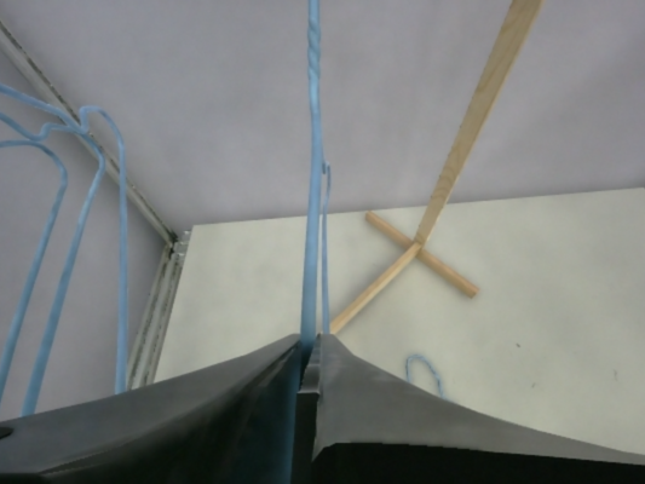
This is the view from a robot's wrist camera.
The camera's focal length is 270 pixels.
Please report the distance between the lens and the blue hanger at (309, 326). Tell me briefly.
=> About 7.4 centimeters from the camera.
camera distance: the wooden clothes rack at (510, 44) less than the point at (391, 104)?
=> yes
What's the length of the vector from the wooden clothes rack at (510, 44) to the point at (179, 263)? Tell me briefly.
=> 64.8 centimeters or so.
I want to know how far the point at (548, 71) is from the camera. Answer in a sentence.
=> It's roughly 42.2 centimeters from the lens.
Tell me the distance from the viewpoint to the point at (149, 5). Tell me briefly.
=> About 33.5 centimeters from the camera.
